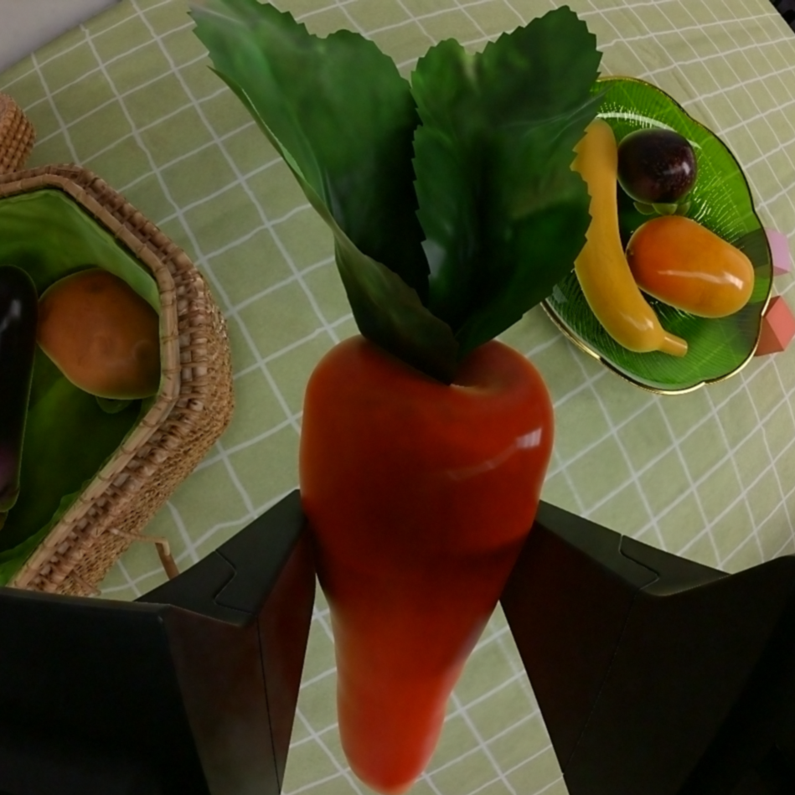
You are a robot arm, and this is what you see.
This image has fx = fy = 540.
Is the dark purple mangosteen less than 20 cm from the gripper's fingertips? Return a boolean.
False
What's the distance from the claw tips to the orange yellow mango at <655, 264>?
29.7 cm.
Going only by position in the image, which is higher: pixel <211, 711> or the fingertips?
The fingertips.
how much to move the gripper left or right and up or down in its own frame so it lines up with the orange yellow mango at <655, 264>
19.9 cm to the right / 5.1 cm up.
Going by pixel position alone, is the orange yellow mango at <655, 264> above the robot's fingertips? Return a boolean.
True.
